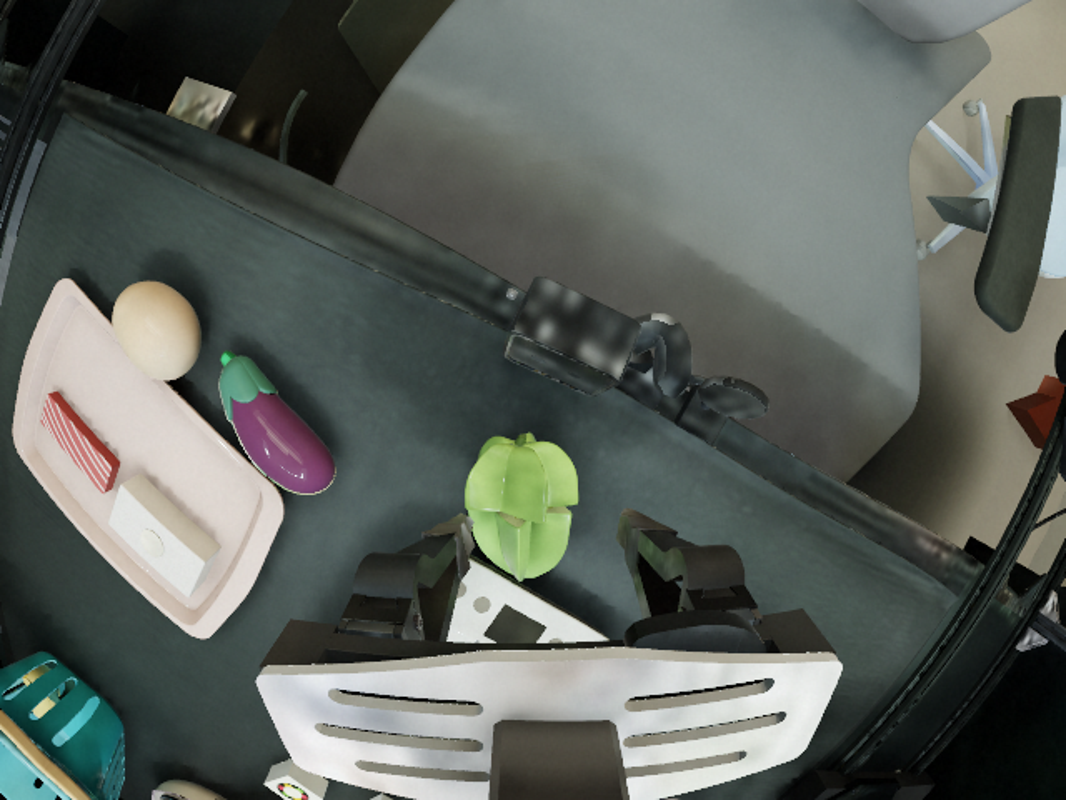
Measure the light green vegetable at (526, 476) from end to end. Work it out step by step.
Actual size ≈ 4.8 cm
Edge pixels: (474, 466), (577, 486)
Size in pixels = sqrt((577 - 474)^2 + (486 - 466)^2) = 105 px
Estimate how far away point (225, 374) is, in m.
0.209
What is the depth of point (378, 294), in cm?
22.9
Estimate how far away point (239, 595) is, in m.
0.245
